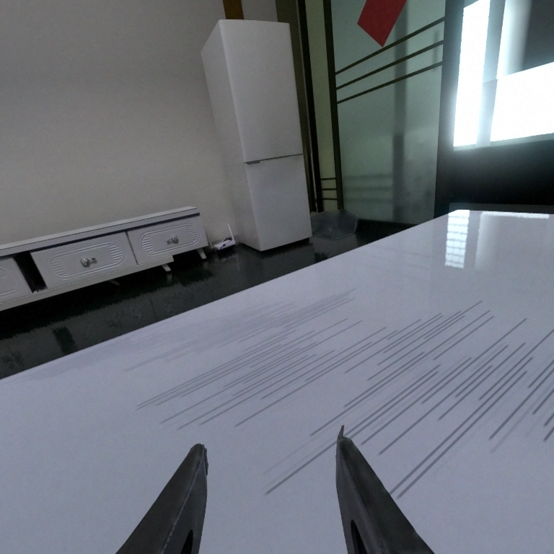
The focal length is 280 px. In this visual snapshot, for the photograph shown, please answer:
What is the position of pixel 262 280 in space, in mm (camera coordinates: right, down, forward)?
(-91, 26, 1830)

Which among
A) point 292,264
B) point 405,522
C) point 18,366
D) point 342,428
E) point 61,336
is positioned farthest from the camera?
point 292,264

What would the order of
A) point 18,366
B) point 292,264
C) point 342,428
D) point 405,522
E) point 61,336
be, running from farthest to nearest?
point 292,264
point 61,336
point 18,366
point 342,428
point 405,522

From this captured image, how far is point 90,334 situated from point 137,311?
25.8 cm

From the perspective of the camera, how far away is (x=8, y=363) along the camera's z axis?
1345 mm

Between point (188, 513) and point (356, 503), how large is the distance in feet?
0.13

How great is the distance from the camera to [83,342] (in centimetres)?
143.1

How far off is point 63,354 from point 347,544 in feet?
5.47

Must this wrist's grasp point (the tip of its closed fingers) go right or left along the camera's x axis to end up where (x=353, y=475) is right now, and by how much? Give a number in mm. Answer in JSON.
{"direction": "right", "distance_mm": 21}

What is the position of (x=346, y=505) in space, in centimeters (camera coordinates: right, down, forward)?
(1.9, 6.2, 7.7)

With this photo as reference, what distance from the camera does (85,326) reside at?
160.0cm

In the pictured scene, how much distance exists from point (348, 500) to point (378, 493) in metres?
0.01

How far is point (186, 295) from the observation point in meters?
1.80

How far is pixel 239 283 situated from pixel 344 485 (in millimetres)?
1785

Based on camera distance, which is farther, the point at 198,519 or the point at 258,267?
the point at 258,267

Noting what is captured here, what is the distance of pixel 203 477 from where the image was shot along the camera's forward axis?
0.270ft

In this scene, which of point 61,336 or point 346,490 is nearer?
point 346,490

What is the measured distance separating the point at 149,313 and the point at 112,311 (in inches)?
11.60

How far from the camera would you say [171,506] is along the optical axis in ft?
0.21

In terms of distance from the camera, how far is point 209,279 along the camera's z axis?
2.01 m

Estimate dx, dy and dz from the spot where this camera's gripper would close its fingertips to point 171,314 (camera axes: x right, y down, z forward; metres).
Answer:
(-0.589, 0.151, 1.488)

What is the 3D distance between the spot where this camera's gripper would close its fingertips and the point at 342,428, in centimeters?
2.4

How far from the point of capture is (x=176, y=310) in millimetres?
1613

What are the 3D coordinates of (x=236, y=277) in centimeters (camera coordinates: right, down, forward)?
(-27.9, 0.3, 196.5)

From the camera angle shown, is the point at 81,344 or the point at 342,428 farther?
the point at 81,344

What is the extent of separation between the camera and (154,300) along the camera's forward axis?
1802mm

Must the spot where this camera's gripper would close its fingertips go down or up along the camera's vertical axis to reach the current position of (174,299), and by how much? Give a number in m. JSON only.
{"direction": "down", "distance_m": 0.085}
